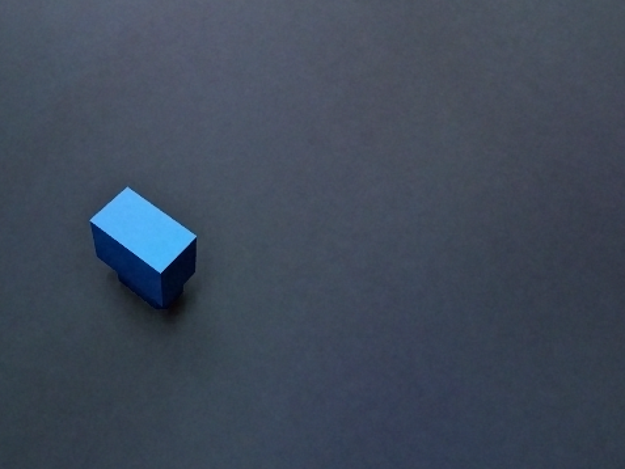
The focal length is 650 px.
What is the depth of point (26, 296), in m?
0.161
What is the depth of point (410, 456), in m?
0.144
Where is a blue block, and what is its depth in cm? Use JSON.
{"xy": [150, 246], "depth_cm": 14.2}
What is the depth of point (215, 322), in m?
0.160
